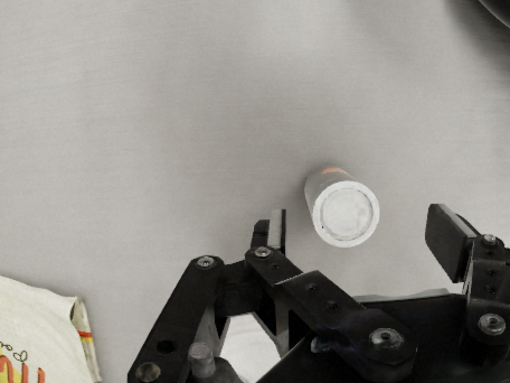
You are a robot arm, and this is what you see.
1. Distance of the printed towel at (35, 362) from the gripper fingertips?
~433 millimeters
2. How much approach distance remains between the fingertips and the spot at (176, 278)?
~107 millimeters
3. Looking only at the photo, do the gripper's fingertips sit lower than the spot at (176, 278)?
no
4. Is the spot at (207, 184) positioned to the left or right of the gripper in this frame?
left
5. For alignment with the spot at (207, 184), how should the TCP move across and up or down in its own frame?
100 millimeters to the left, 28 millimeters down
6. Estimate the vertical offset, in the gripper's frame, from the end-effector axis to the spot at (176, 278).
115 millimeters down
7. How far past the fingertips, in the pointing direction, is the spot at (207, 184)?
~124 millimeters
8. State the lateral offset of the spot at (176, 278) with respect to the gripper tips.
134 millimeters to the left
